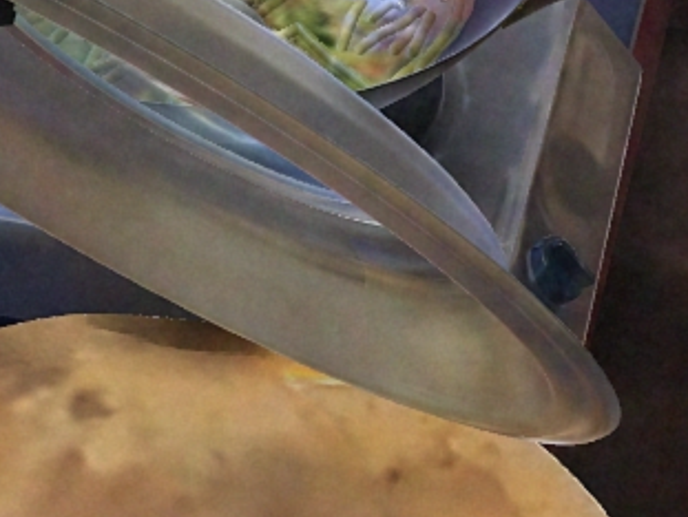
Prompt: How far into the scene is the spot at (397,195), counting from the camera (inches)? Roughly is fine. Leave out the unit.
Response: 18

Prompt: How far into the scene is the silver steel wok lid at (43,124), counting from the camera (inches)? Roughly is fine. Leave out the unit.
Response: 28

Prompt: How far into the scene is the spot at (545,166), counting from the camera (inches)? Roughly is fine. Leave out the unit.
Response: 43

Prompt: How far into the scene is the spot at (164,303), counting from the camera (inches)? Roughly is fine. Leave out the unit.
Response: 41

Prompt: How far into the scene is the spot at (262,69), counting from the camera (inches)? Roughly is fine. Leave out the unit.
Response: 19

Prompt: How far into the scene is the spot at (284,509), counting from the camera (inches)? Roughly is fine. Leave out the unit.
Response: 37

